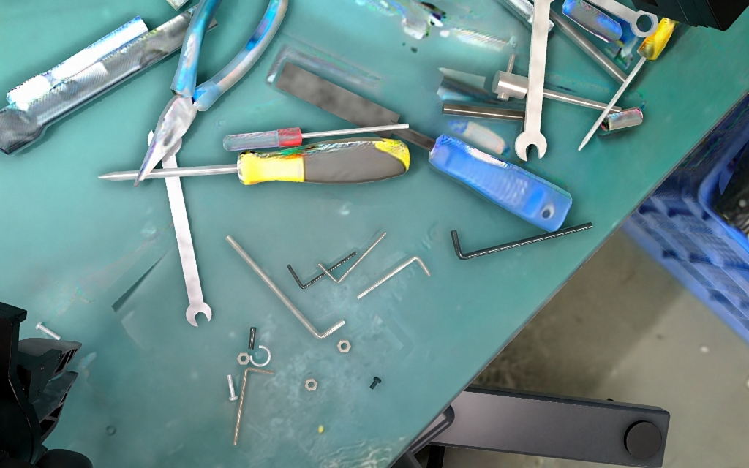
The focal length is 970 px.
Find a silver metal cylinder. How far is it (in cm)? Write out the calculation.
Pixel: (504, 85)
Endpoints: (498, 70), (526, 92)
Span in pixels = √((526 - 498)² + (92 - 70)²) = 36 px
Real span ≈ 2.5 cm
Distance from the camera = focal length · real span / span in pixels = 970 · 2.5 / 36 = 67.4 cm
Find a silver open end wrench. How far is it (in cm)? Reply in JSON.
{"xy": [189, 263], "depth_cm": 66.0}
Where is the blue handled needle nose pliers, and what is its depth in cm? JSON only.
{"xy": [183, 80], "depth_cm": 63.2}
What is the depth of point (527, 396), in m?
1.405
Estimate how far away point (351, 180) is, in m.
0.654
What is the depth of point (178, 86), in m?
0.632
